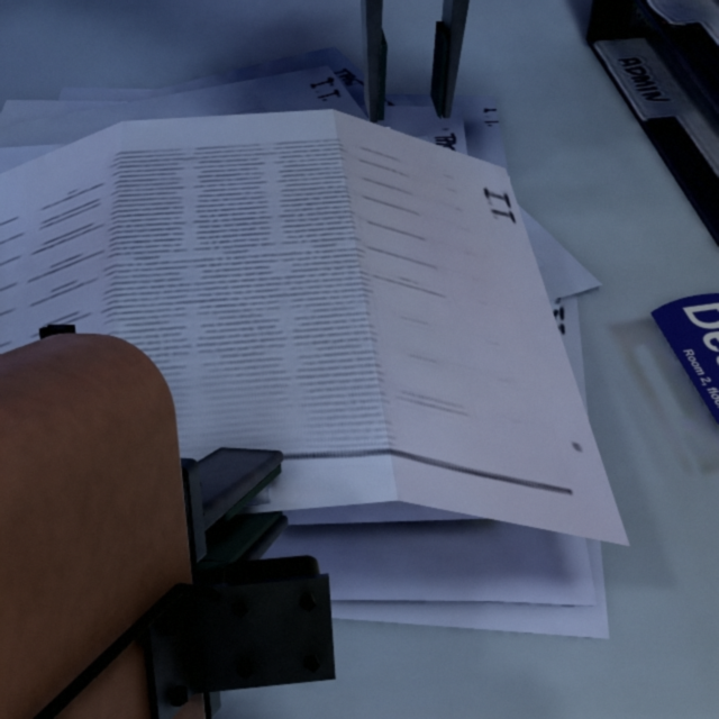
In this image, the depth of the spot at 66,562 is roughly 0.225 m.
From where the picture was taken, the spot at 425,180 is about 0.507 m away.
Of the spot at 23,231 and the spot at 29,707, the one sitting further away is the spot at 23,231.
Between the spot at 324,158 and the spot at 712,90, the one lying at greater depth is the spot at 712,90.
The range from the camera to the spot at 127,123 is 0.503 m.
